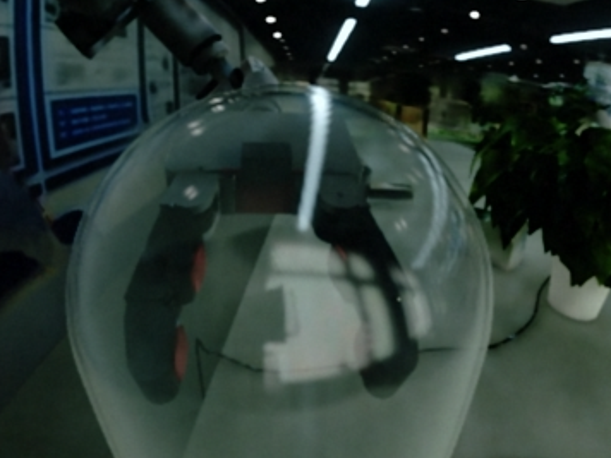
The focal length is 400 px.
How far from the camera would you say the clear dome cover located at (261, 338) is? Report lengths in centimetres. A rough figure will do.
about 7cm

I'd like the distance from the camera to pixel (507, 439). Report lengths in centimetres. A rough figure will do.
about 31cm

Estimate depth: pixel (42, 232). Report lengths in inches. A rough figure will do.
about 61in

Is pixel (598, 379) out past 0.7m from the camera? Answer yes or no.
no

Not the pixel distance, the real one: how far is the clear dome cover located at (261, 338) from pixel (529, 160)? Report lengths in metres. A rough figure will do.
about 0.49m

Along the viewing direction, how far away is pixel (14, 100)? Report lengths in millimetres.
about 1298mm

